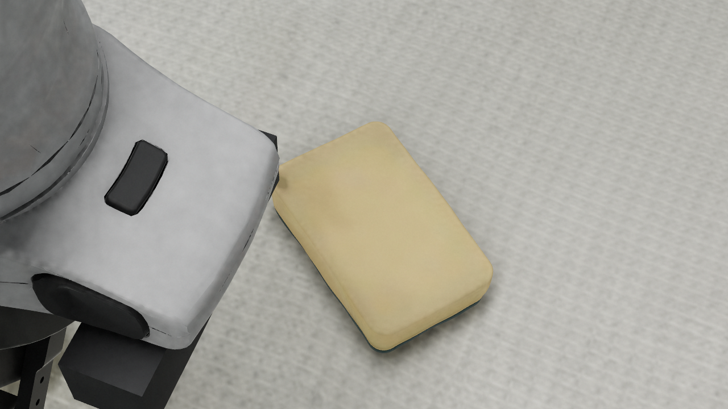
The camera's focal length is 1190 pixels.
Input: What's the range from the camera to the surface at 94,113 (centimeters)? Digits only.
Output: 31.2
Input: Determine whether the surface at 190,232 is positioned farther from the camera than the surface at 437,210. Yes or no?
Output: no
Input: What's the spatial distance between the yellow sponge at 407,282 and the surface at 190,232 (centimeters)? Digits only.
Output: 29.8
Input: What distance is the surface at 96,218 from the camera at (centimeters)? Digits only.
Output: 30.6
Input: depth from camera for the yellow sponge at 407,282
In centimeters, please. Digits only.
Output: 60.0
